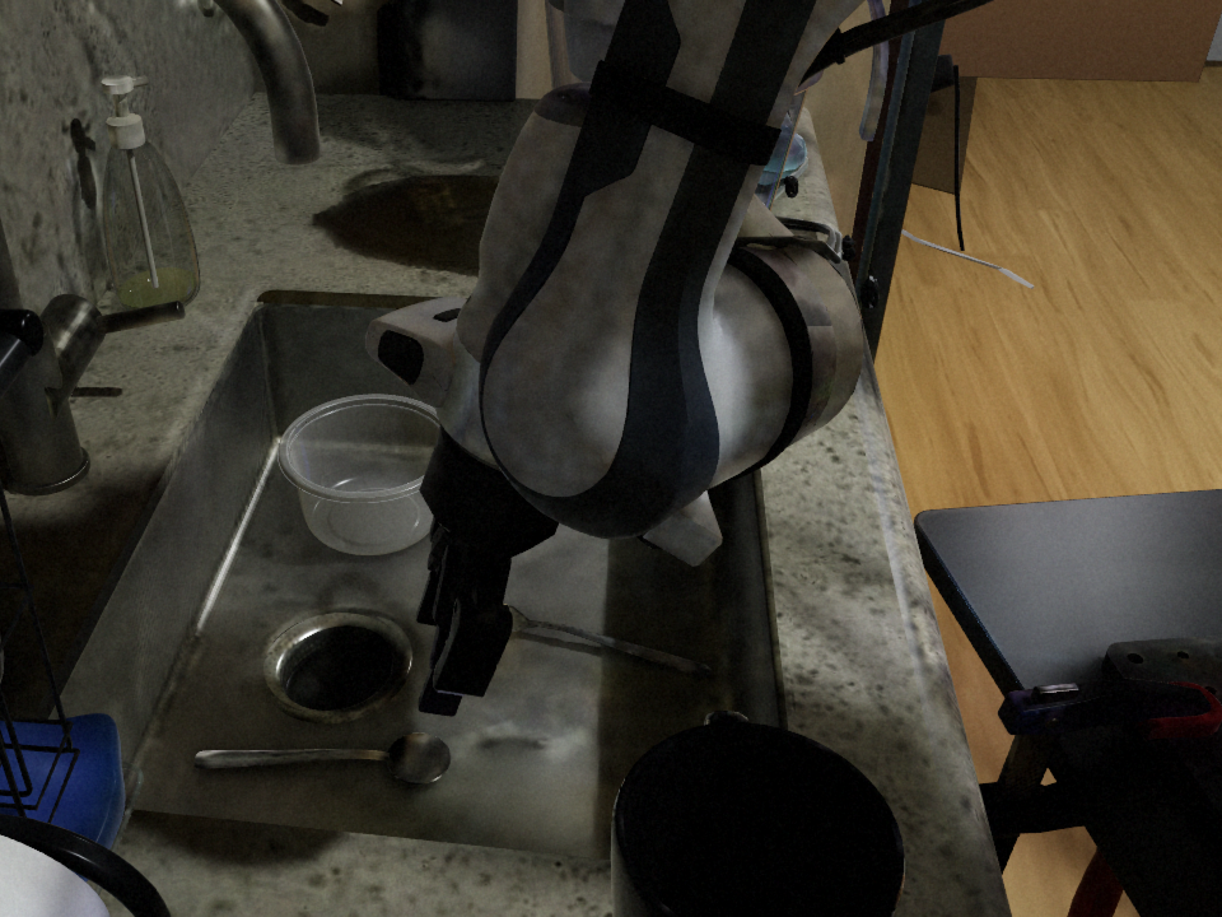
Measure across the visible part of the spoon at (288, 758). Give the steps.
Physical size ~ 16.7 cm
Opposite edges: (195, 758), (450, 758)
Apparent size = 450 - 195 = 255 px
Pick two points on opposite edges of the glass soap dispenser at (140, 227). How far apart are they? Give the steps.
Physical size ~ 6.6 cm
Opposite edges: (104, 233), (189, 219)
Apparent size = sqrt((189 - 104)**2 + (233 - 219)**2) = 86 px
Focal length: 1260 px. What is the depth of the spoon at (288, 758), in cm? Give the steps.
Distance = focal length * physical size / apparent size = 1260 * 16.7 / 255 = 82.5 cm
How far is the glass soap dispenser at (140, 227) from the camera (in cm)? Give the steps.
Distance = focal length * physical size / apparent size = 1260 * 6.6 / 86 = 96.7 cm
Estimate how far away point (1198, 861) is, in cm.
57.2
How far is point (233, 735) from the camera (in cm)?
84.3
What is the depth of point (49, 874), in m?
0.40
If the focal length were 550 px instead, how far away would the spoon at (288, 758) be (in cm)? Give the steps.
Distance = focal length * physical size / apparent size = 550 * 16.7 / 255 = 36.0 cm
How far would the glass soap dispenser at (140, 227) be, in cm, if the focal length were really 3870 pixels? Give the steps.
Distance = focal length * physical size / apparent size = 3870 * 6.6 / 86 = 297.0 cm
